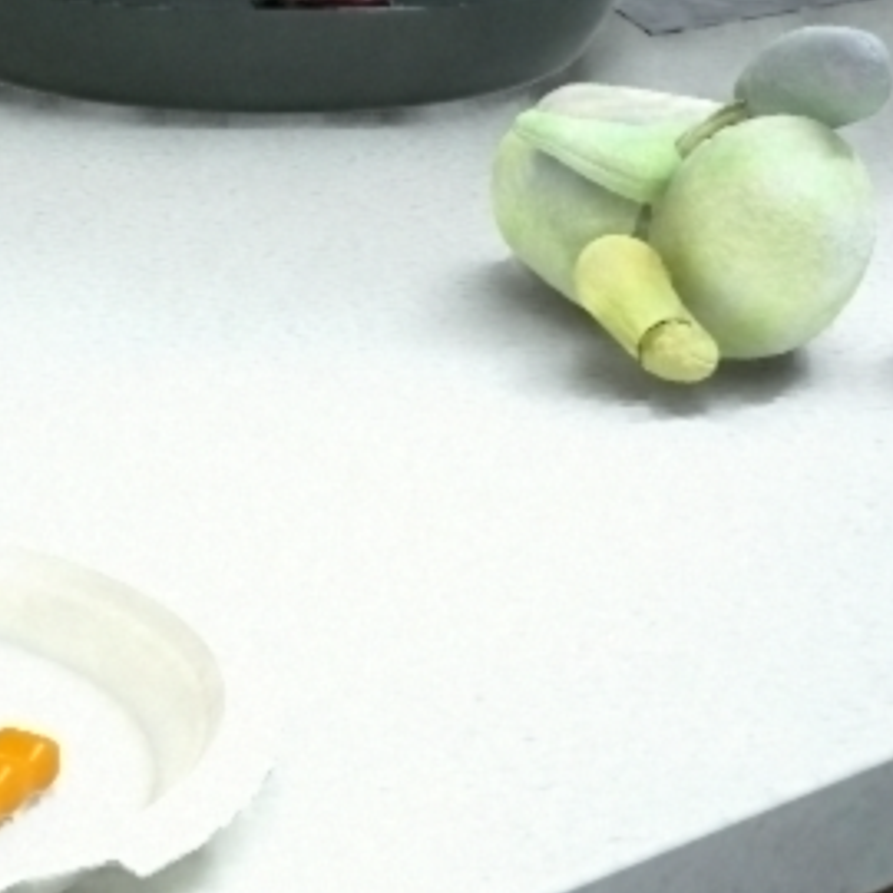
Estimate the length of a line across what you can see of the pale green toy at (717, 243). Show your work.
True span ≈ 6.8 cm
Edges: (682, 96), (745, 356)
Span in the image = √((745 − 682)² + (356 − 96)²) = 268 px
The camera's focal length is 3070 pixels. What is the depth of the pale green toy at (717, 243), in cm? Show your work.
Depth = focal length × true span / span in the image = 3070 × 6.8 / 268 = 77.9 cm
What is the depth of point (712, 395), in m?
0.723
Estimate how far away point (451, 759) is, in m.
0.542
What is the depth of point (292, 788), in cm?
53.1
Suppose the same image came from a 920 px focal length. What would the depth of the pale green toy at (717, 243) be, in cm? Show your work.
Depth = focal length × true span / span in the image = 920 × 6.8 / 268 = 23.3 cm
